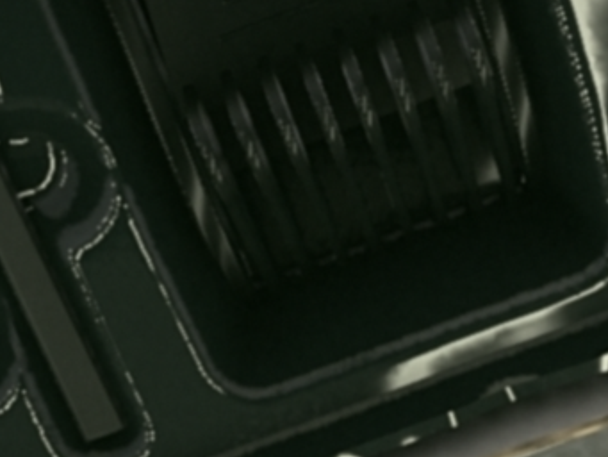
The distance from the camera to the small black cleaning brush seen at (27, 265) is 20.0 cm.
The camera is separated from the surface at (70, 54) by 19.1 cm.
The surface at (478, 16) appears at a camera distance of 20.5 cm.
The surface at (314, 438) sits 20.7 cm from the camera.
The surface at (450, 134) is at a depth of 20.8 cm.
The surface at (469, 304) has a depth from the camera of 20.7 cm.
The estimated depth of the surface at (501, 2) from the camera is 20.3 cm.
